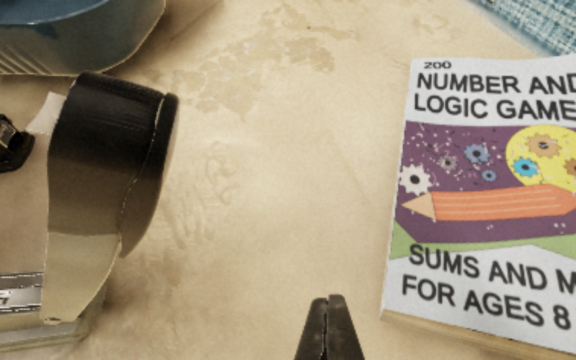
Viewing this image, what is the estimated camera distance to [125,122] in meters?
0.084

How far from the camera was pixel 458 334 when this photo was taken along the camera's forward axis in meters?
0.171

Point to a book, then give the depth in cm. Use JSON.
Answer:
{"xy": [557, 257], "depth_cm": 16.2}

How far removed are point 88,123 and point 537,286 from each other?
0.185 meters

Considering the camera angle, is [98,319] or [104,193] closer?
[104,193]

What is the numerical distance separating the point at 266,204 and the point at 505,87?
185 mm

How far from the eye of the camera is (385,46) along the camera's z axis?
30.5 centimetres

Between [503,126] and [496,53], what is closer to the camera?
[503,126]

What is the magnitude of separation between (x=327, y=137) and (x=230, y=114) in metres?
0.081

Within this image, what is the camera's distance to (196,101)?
28.8 cm

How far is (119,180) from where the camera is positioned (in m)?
0.093

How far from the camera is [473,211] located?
0.187m

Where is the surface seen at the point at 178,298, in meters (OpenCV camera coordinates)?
(-0.055, 0.057, 0.208)

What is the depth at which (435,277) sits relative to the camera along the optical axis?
0.564ft

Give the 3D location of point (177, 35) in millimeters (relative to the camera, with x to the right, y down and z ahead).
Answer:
(-112, -152, 343)

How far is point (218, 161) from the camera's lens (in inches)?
9.94

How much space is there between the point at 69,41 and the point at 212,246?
201 millimetres
